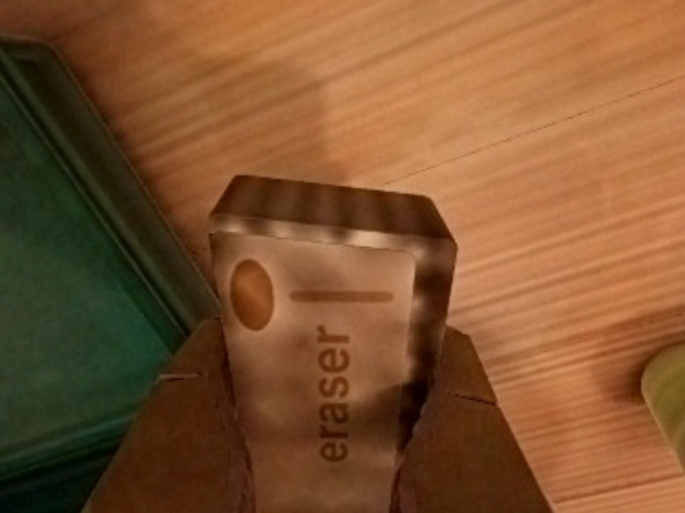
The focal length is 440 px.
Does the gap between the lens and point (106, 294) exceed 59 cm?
Nope.

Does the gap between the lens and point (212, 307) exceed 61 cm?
Nope.

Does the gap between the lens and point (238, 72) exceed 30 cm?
Nope.

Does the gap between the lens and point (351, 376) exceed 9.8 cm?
Yep.

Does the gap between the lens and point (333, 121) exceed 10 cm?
Yep.

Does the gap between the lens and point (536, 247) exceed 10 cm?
Yep.

